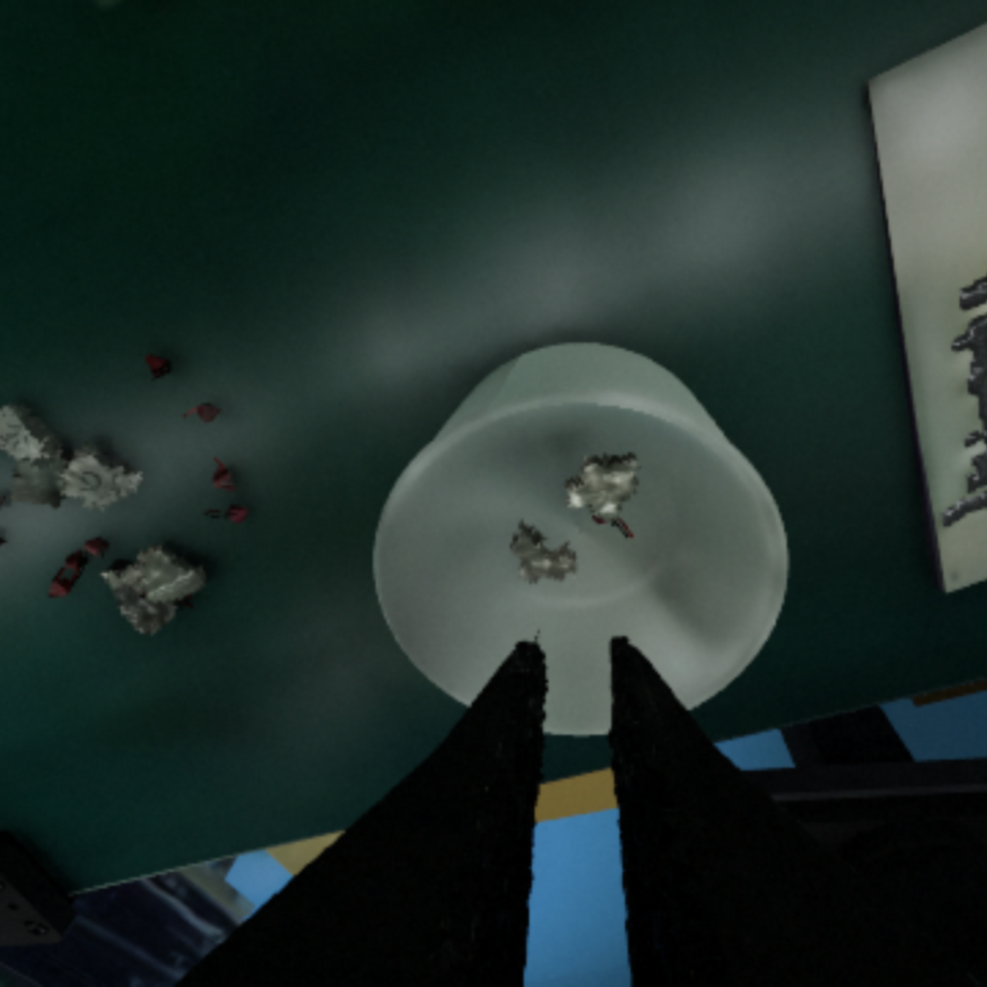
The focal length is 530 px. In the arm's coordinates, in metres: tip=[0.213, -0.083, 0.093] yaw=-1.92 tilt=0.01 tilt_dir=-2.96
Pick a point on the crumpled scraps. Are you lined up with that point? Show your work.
Crumpled scraps: at (612, 472)
Where the gripper would land: (574, 532)
Error right in the picture ≈ 0.009 m
Error up in the picture ≈ 0.020 m
Picture right, in the arm's axes = (cos(yaw), sin(yaw)) = (cos(-1.92), sin(-1.92)) = (-0.342, -0.940)
Picture up, in the arm's axes = (-sin(yaw), cos(yaw)) = (0.940, -0.342)
Move = error right × picture right + error up × picture up = 0.009 × (-0.342, -0.940) + 0.020 × (0.940, -0.342) = (0.016, -0.015) m
New position = tip + move = (0.213, -0.083) + (0.016, -0.015) = (0.229, -0.098) m
Distance to move = √(0.016² + (-0.015)²) = 0.022 m
Lined up (within 0.02 m)? 0.022 ≥ 0.02, so no
